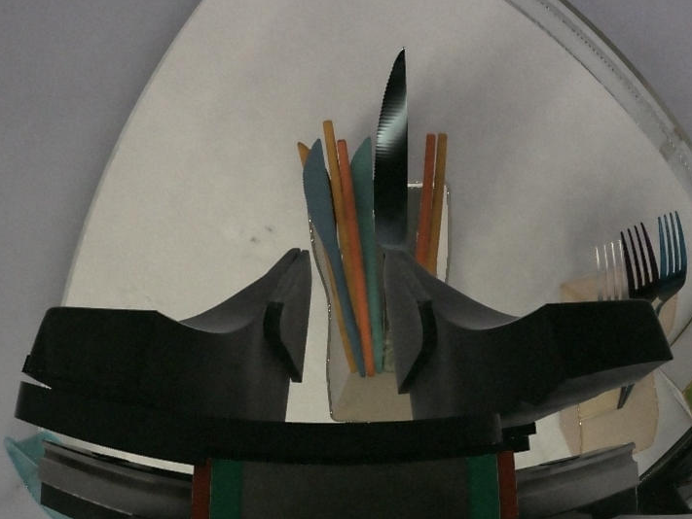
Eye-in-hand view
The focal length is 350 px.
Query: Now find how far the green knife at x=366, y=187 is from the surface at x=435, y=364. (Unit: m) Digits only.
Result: 0.119
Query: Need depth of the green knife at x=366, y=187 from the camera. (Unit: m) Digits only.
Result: 0.186
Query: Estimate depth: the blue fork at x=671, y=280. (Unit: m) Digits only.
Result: 0.162
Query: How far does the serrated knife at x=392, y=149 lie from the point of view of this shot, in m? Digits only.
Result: 0.174
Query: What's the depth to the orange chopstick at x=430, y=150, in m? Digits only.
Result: 0.168
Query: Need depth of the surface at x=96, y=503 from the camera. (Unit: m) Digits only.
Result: 0.029
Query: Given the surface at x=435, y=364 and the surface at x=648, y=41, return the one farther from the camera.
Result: surface at x=648, y=41
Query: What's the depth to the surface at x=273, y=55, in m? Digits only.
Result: 0.240
